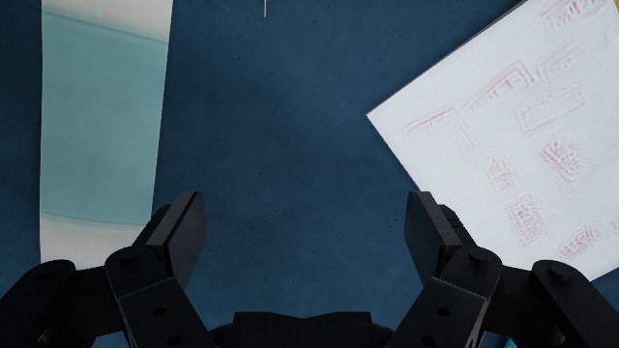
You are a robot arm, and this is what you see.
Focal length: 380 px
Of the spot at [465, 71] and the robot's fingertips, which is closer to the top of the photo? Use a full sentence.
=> The spot at [465, 71] is nearer the top of the photo than the robot's fingertips.
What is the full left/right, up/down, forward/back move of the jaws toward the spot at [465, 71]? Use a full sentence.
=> Seen from the gripper's frame, the fingertips reach the spot at [465, 71] by moving 9.3cm right, 3.6cm up and 9.9cm forward.
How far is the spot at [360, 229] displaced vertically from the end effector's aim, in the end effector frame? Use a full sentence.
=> The gripper's vertical error to the spot at [360, 229], expressed in its own frame, is 7.5cm down.
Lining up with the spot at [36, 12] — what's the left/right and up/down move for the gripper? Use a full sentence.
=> The in-plane displacement between the gripper axis and the spot at [36, 12] amounts to 14.8cm left and 6.8cm up.
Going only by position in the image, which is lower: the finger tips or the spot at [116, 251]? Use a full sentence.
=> The spot at [116, 251] is lower in the image.
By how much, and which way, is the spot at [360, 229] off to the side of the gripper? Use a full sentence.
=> In the left-right direction, the spot at [360, 229] is displaced from the claw by 3.8cm right.
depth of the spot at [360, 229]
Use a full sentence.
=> In this image, the depth of the spot at [360, 229] is roughly 27.3cm.
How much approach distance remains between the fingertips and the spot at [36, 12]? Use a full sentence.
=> Counting only the direction the gripper points, the spot at [36, 12] is ahead of the jaw tips by 9.6cm.
